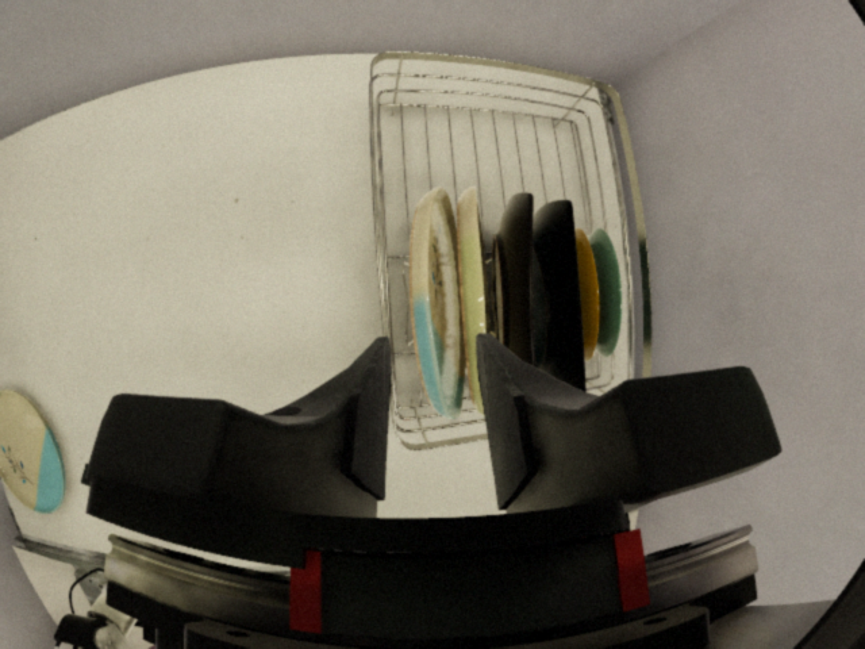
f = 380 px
Counting only the direction the gripper points, the beige green plate at 465,225 is ahead of the jaw tips by 12.7 cm.
The lateral correction needed for the beige green plate at 465,225 is to the right.
To reach the spot at pixel 350,321, the hand has to go left.
Along where the gripper points, the separation between its tips and the spot at pixel 433,352 is 4.8 cm.
Relative to the jaws, the side-to-side position of the spot at pixel 212,153 is 26.7 cm left.
The spot at pixel 212,153 lies at roughly 38.2 cm from the camera.
